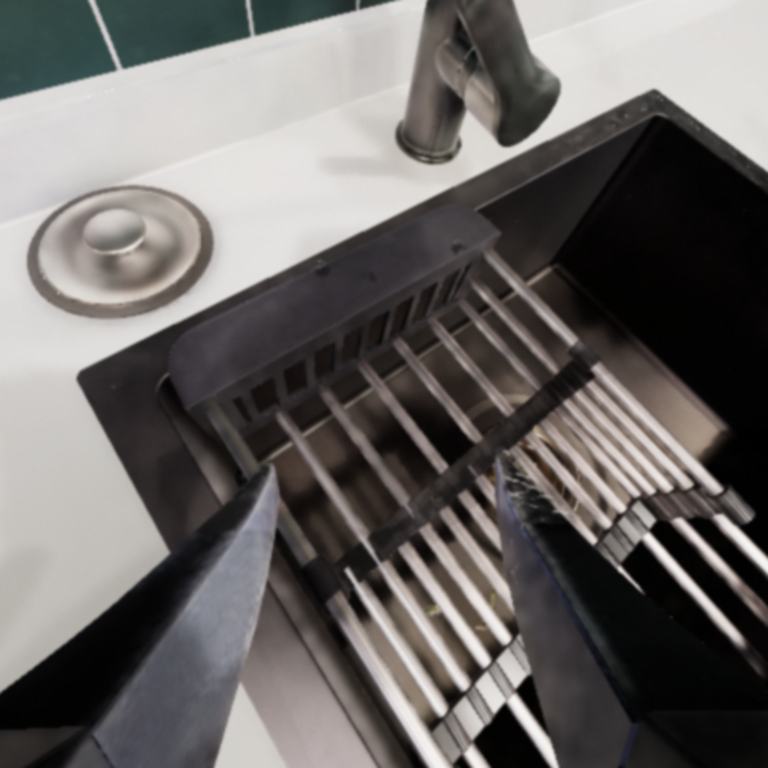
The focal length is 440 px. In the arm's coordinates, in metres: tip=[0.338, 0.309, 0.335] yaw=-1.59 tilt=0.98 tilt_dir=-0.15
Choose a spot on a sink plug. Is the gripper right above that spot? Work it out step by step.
Sink plug: pixel (90, 261)
Where the gripper would land: (342, 550)
Error right in the image ≈ -0.141 m
Error up in the image ≈ 0.128 m
Image right, in the arm's axes = (cos(yaw), sin(yaw)) = (cos(-1.59), sin(-1.59)) = (-0.019, -1.000)
Image up, in the arm's axes = (-sin(yaw), cos(yaw)) = (1.000, -0.019)
Move = error right × image right + error up × image up = -0.141 × (-0.019, -1.000) + 0.128 × (1.000, -0.019) = (0.131, 0.139) m
New position = tip + move = (0.338, 0.309) + (0.131, 0.139) = (0.469, 0.448) m
Length of the move = √(0.131² + 0.139²) = 0.191 m
Lined up (within 0.02 m)? 0.191 ≥ 0.02, so no
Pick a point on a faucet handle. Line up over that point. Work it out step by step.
Faucet handle: pixel (506, 71)
Where the gripper would land: (342, 550)
Error right in the image ≈ 0.058 m
Error up in the image ≈ 0.181 m
Image right, in the arm's axes = (cos(yaw), sin(yaw)) = (cos(-1.59), sin(-1.59)) = (-0.019, -1.000)
Image up, in the arm's axes = (-sin(yaw), cos(yaw)) = (1.000, -0.019)
Move = error right × image right + error up × image up = 0.058 × (-0.019, -1.000) + 0.181 × (1.000, -0.019) = (0.180, -0.061) m
New position = tip + move = (0.338, 0.309) + (0.180, -0.061) = (0.518, 0.248) m
Length of the move = √(0.180² + (-0.061)²) = 0.190 m
Lined up to begin with (within 0.02 m)? 0.190 ≥ 0.02, so no
